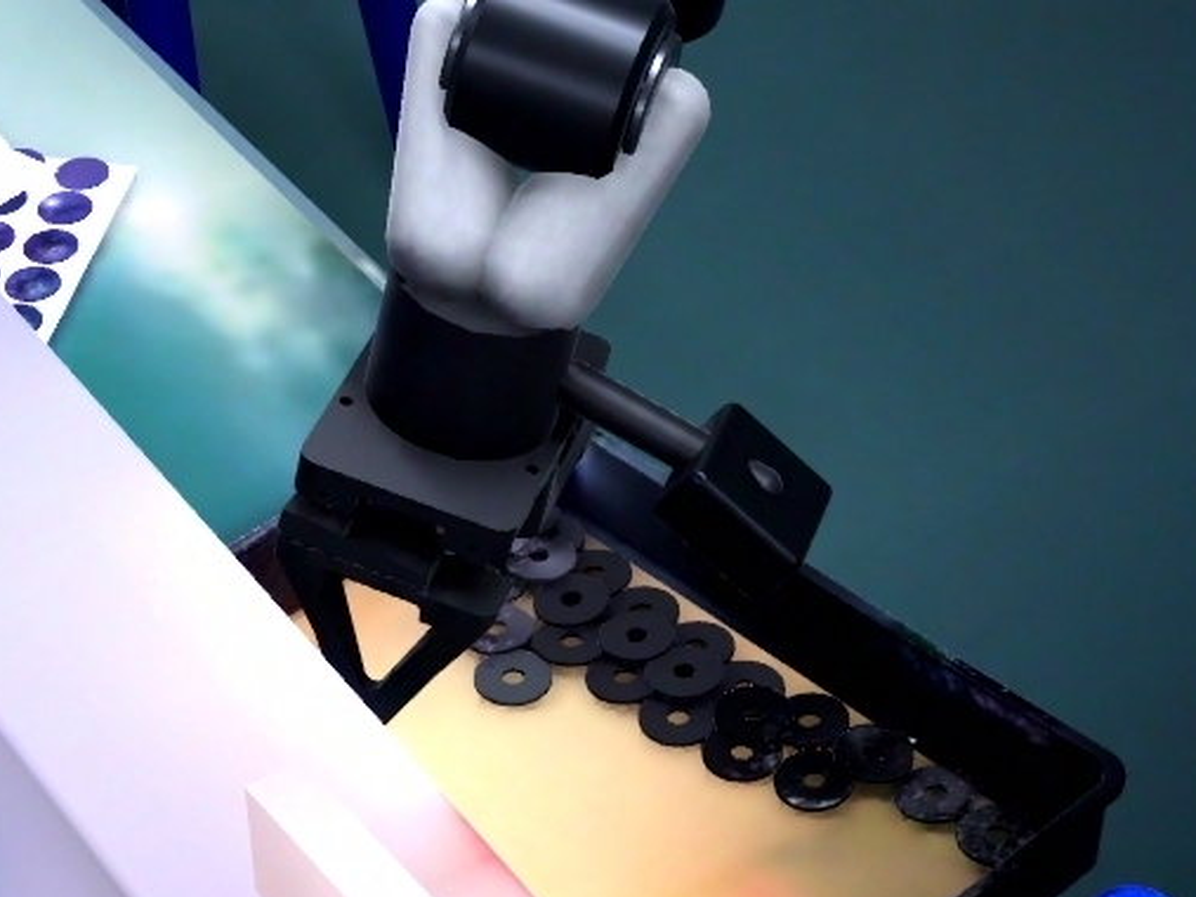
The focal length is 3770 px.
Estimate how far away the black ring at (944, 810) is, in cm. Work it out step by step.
Real size ~ 2.9 cm
Opposite edges: (894, 794), (976, 794)
Apparent size = 976 - 894 = 82 px
Depth = focal length * real size / apparent size = 3770 * 2.9 / 82 = 133.3 cm
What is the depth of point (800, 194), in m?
2.863
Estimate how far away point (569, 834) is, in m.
1.328
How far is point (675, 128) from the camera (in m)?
1.037
